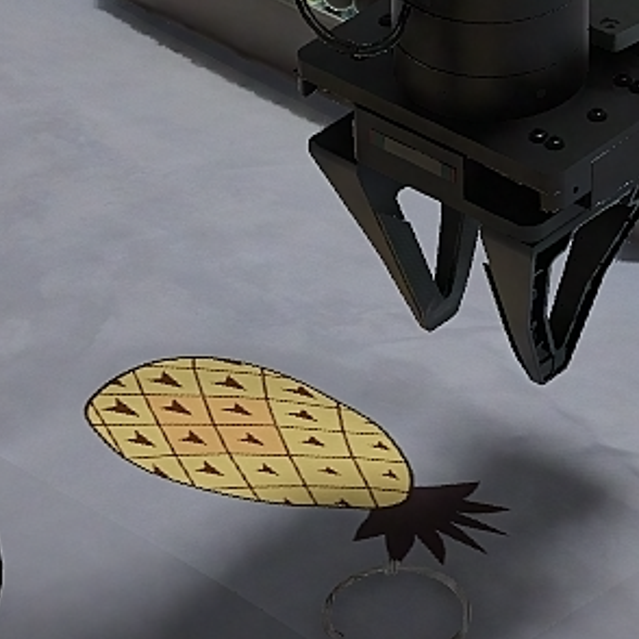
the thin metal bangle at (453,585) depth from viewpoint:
1.158 m.
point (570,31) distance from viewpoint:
1.053 m.
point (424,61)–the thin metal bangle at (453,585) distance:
0.188 m.
